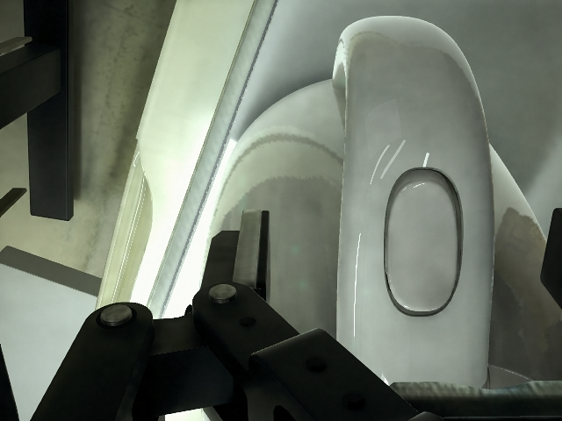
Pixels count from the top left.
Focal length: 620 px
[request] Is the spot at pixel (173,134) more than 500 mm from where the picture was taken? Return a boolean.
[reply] False
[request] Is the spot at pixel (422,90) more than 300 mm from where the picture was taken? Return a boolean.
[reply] False
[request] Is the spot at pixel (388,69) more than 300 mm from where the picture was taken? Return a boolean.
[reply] False
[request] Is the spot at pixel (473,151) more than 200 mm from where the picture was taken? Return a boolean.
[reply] False
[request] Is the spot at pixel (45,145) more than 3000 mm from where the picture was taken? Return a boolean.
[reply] False
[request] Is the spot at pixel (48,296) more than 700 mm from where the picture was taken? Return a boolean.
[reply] False
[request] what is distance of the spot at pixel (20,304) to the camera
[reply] About 555 mm
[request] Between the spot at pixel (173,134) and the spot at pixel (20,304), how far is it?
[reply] About 300 mm
